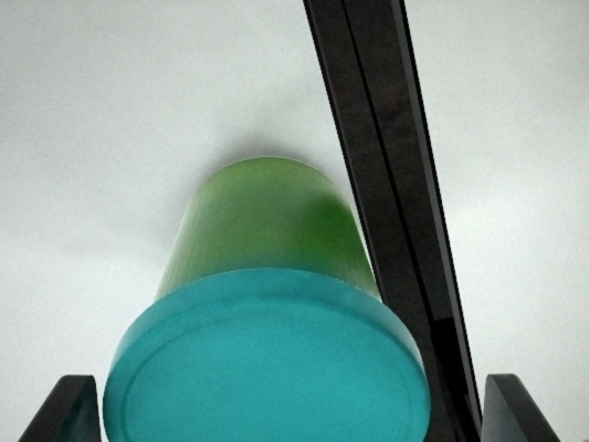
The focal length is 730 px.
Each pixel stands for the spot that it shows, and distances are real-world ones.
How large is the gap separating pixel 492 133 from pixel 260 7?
71 millimetres

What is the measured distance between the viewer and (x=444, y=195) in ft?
0.691

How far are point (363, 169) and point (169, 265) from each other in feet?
2.963

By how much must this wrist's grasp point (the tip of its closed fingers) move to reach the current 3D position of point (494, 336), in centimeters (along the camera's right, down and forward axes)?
(6.7, 0.0, 6.7)

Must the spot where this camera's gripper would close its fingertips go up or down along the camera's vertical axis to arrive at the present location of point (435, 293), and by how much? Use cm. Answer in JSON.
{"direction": "down", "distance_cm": 8.1}

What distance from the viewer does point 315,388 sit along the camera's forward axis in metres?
0.155

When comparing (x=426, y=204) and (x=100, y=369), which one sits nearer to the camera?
(x=100, y=369)

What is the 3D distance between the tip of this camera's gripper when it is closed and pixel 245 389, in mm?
22

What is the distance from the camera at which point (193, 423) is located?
6.31 inches

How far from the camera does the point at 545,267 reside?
226mm

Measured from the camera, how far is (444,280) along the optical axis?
118.8cm

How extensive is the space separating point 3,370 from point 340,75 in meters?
0.791

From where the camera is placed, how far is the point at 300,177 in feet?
0.659

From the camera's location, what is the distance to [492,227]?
217 mm

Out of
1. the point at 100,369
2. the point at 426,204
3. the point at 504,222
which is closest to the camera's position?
the point at 504,222

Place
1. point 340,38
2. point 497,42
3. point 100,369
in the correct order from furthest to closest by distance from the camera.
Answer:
point 340,38 > point 100,369 > point 497,42

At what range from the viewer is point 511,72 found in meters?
0.190

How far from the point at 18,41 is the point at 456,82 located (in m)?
0.116

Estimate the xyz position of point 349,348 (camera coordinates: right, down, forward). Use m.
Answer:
(0.011, 0.026, 0.149)

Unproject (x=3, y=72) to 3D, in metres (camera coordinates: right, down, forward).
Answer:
(-0.078, -0.040, 0.196)

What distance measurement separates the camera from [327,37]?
3.147 ft

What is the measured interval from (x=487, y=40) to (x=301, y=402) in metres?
0.102

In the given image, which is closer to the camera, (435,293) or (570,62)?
(570,62)

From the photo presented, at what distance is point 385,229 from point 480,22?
0.954 m

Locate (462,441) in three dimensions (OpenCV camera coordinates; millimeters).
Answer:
(70, 92, 305)

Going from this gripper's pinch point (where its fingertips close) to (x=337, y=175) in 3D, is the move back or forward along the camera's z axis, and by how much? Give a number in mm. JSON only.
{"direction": "forward", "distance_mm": 42}

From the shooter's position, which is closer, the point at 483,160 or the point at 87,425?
the point at 87,425
